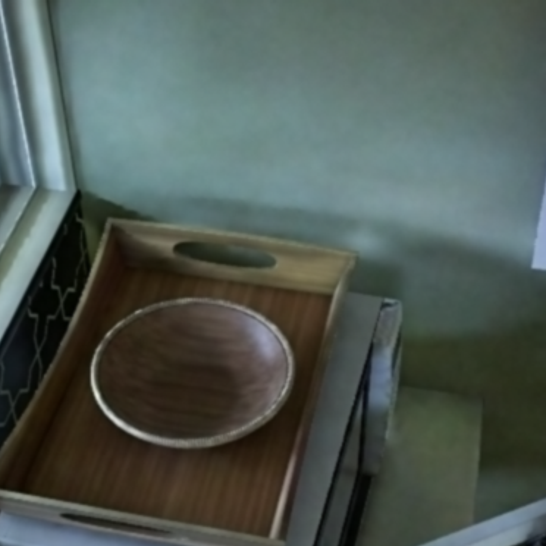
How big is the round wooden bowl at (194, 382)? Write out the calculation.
Physical size ≈ 25.2 cm
Edge pixels: (91, 373), (295, 373)
Apparent size = 295 − 91 = 204 px
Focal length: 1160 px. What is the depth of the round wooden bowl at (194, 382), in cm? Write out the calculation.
Depth = focal length × physical size / apparent size = 1160 × 25.2 / 204 = 143.3 cm
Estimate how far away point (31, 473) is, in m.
1.390
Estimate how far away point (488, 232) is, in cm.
164.1
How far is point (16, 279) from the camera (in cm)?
160.9
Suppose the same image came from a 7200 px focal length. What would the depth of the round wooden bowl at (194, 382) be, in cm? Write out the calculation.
Depth = focal length × physical size / apparent size = 7200 × 25.2 / 204 = 889.4 cm
